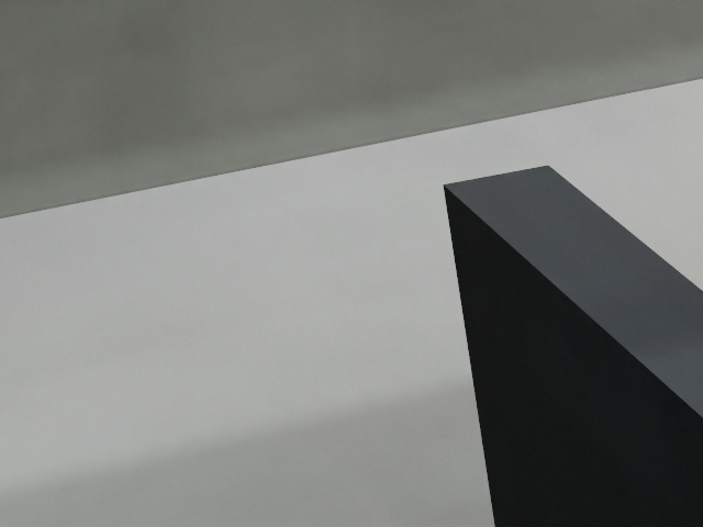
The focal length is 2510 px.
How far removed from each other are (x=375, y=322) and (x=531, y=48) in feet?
1.112

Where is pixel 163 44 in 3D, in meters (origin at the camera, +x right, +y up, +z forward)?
(-0.082, 0.095, 1.086)

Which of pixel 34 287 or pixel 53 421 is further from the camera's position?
pixel 34 287

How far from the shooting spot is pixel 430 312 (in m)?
1.484

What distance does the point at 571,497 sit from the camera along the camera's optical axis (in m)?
0.522

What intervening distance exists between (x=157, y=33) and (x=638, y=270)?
594 mm

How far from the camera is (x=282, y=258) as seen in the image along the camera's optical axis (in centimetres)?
155.8

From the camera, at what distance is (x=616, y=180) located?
1.660 m

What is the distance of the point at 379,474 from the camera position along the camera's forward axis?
4.293ft

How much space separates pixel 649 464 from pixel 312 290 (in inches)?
40.69

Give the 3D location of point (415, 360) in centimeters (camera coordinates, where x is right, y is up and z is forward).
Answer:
(3.7, -5.5, 142.7)

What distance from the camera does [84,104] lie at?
1080 millimetres

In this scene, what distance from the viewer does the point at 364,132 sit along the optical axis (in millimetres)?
1147

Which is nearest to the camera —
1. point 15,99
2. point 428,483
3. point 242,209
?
point 15,99

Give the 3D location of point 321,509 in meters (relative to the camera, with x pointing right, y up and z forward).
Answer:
(-0.015, -0.125, 1.277)

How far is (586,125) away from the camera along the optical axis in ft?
5.745

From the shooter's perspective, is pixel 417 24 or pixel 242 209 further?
pixel 242 209

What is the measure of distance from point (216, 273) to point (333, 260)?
0.240ft

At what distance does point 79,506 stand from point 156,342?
19.0cm

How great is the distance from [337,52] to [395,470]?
0.277 metres

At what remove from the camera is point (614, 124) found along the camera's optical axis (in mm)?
1752

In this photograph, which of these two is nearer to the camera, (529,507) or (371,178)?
(529,507)

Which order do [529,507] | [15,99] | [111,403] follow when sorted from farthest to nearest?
[111,403], [15,99], [529,507]
